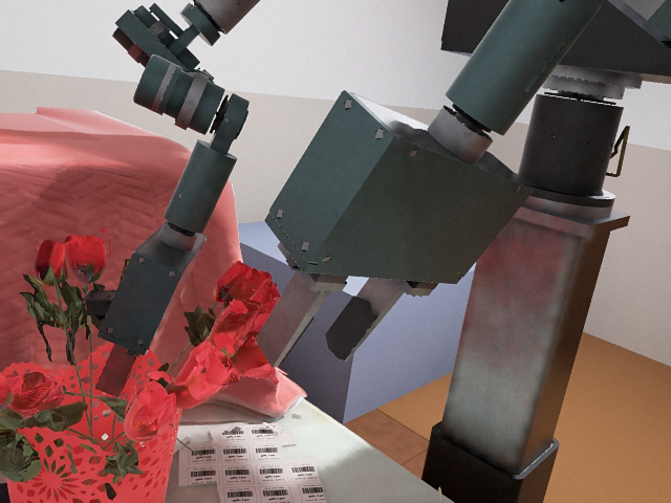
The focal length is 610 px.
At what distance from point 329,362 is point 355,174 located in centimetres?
204.5

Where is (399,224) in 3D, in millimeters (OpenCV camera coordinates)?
(35, -14, 324)

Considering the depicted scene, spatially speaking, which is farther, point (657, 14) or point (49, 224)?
point (49, 224)

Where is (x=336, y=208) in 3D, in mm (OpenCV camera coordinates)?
(0, -21, 293)

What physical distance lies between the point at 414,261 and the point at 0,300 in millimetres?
477

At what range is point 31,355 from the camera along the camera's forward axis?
26.29 inches

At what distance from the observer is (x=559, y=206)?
0.682 m

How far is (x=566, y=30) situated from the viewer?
29.4 cm

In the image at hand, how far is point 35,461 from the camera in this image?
468 mm

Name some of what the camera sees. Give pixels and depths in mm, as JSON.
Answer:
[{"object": "red rose", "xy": [210, 377], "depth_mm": 429}]

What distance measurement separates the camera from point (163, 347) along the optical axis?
0.785 meters

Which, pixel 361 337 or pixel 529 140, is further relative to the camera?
pixel 529 140

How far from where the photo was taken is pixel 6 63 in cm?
197.7

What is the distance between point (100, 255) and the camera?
0.630m

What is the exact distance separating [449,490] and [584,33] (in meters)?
0.601

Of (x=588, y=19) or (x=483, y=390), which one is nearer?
(x=588, y=19)

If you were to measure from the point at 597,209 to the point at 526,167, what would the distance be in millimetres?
94

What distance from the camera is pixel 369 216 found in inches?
11.96
